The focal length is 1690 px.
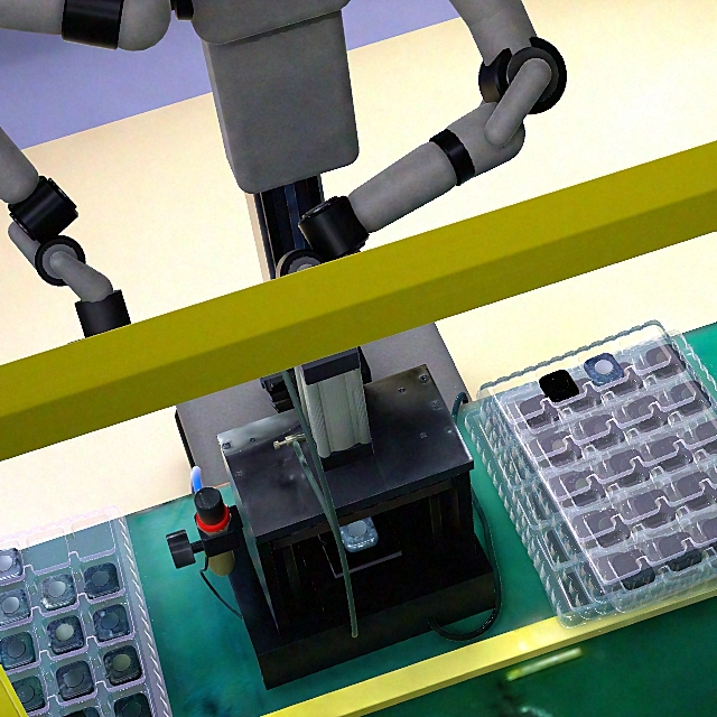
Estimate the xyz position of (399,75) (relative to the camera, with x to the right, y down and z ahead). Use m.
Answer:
(0.088, -0.607, 3.630)

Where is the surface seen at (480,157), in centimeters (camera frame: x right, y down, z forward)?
(13.7, -22.7, 190.5)

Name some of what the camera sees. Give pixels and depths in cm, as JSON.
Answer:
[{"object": "black press machine", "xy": [406, 422], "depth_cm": 173.8}, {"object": "watch case", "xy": [112, 627], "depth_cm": 196.2}, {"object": "clear tray", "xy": [645, 486], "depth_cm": 193.4}]

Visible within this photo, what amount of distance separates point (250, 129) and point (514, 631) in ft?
2.327

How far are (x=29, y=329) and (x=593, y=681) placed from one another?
170.3cm

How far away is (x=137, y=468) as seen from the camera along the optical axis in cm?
304.1

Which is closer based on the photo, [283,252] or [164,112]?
[283,252]

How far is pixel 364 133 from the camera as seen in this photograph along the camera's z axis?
3.528m

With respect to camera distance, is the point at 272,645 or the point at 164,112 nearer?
the point at 272,645

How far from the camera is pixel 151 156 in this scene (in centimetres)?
354.6

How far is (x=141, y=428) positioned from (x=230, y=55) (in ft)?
3.919

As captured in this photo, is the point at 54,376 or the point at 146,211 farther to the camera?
the point at 146,211

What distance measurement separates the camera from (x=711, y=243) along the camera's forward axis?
3246 mm

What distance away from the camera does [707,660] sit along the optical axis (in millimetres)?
1892

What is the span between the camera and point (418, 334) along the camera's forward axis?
9.553 feet

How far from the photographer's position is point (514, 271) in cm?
76.5

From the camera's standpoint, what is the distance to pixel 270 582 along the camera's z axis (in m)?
1.764

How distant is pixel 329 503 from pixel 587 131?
6.553 feet
